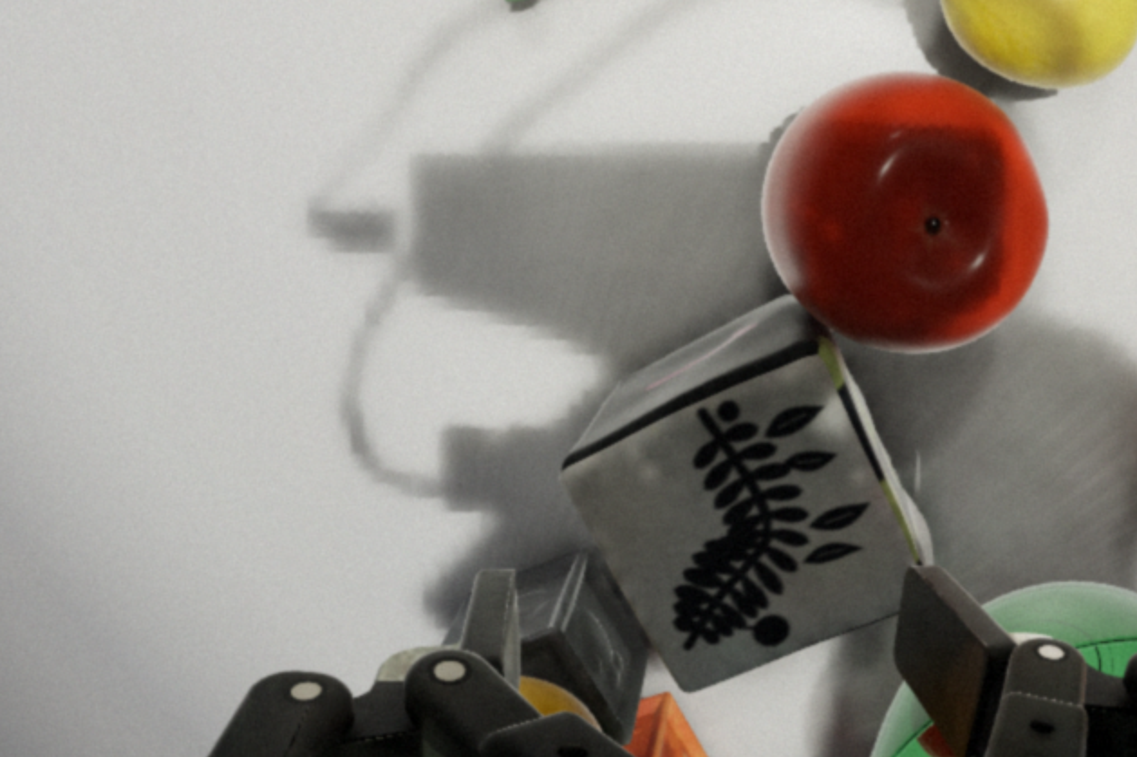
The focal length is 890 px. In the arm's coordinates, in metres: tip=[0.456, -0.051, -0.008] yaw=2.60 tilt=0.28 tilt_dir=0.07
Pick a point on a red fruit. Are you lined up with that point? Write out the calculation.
Red fruit: at (893, 167)
Going straight down, the gripper lands at: (720, 481)
Offset right in the picture ≈ 0.036 m
Offset up in the picture ≈ 0.079 m
Picture right, in the arm's axes = (cos(yaw), sin(yaw)) = (cos(2.60), sin(2.60)) = (-0.857, 0.516)
Picture up, in the arm's axes = (-sin(yaw), cos(yaw)) = (-0.516, -0.857)
Move = offset right * picture right + offset up * picture up = 0.036 * (-0.857, 0.516) + 0.079 * (-0.516, -0.857) = (-0.072, -0.049) m
New position = tip + move = (0.456, -0.051) + (-0.072, -0.049) = (0.384, -0.100) m
Distance to move = sqrt((-0.072)^2 + (-0.049)^2) = 0.087 m
Lined up (within 0.02 m)? 0.087 >= 0.02, so no
